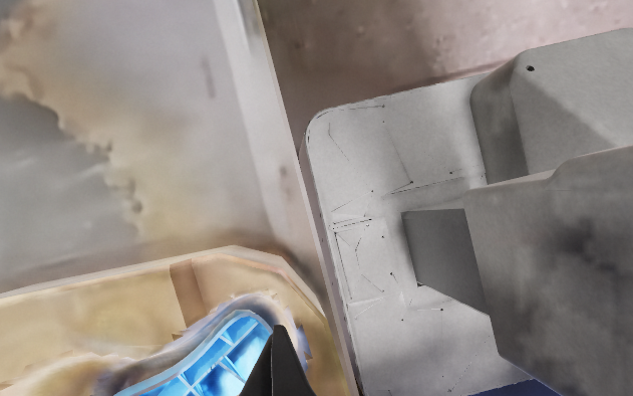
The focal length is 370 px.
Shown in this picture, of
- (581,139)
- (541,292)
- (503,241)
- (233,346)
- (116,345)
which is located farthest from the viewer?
(581,139)

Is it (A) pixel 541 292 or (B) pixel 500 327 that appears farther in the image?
(B) pixel 500 327

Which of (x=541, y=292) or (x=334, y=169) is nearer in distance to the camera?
(x=541, y=292)

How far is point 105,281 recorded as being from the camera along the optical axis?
10.0 centimetres

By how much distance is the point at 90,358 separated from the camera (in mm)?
110

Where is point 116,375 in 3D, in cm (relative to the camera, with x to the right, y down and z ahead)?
(-7.0, 6.2, 12.4)

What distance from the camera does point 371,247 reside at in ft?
1.95

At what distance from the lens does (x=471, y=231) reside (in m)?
0.36

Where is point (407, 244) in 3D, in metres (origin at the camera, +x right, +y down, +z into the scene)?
(0.146, 0.076, 0.604)

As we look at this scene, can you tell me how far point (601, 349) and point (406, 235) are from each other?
0.37m

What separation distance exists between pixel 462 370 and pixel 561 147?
364 mm

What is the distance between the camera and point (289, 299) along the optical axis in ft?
0.37

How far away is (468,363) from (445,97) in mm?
427

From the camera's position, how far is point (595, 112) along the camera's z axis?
1.489 ft

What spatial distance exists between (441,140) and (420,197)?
98mm

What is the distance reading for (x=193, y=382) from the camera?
0.393ft

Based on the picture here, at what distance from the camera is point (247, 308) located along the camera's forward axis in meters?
0.13

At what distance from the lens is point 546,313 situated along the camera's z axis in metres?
0.28

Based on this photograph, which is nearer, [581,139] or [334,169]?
[581,139]

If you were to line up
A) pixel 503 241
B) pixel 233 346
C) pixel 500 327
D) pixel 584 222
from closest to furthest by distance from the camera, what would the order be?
1. pixel 233 346
2. pixel 584 222
3. pixel 503 241
4. pixel 500 327

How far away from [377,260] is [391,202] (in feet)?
0.31

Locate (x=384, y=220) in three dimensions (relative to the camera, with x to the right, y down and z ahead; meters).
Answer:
(0.108, 0.037, 0.600)

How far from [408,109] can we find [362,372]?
425mm
